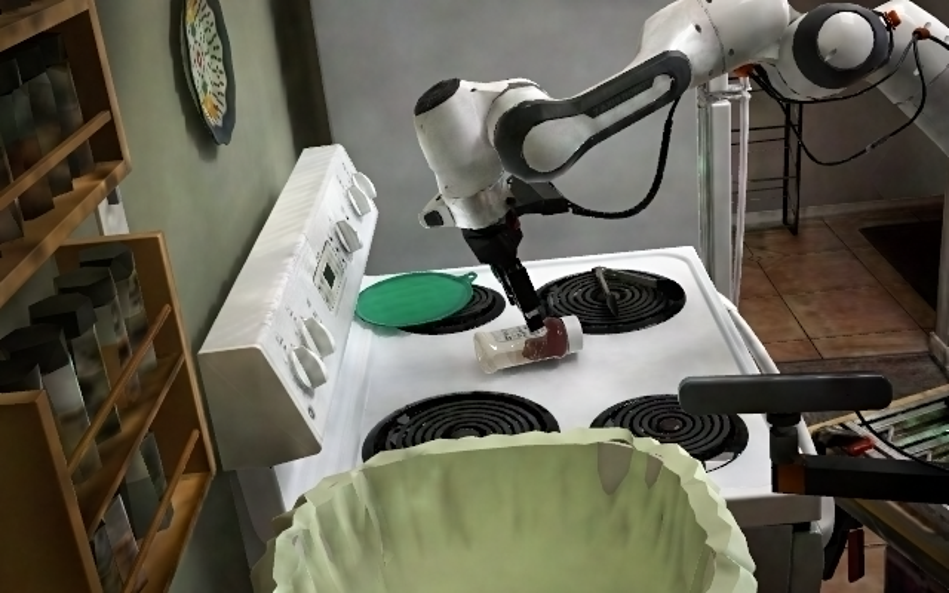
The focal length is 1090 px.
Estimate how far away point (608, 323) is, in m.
1.62
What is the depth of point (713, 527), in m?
0.80
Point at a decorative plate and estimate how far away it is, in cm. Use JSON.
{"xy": [203, 76], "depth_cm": 141.3}
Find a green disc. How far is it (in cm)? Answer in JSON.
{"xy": [377, 309], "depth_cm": 173.6}
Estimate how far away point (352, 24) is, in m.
1.94
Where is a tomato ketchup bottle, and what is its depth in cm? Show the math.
Position in the image: (512, 340)
Edge pixels: (475, 354), (567, 335)
Apparent span = sqrt((567 - 475)**2 + (354 - 335)**2) = 94 px
Real span ~ 13.5 cm
Distance = focal length * real span / apparent span = 1090 * 13.5 / 94 = 156.5 cm
